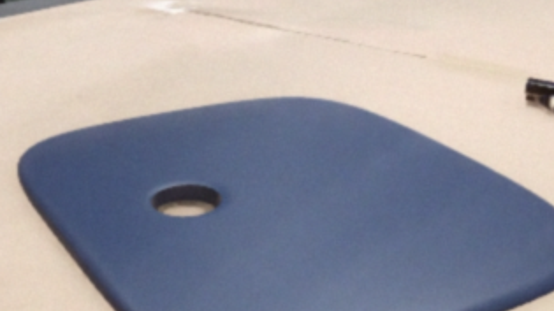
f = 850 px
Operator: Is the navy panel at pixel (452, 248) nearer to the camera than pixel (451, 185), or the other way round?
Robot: The navy panel at pixel (452, 248) is closer to the camera.
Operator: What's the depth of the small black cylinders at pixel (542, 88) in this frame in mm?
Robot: Maybe 524 millimeters.
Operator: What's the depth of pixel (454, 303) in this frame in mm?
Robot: Estimated at 310 millimeters.
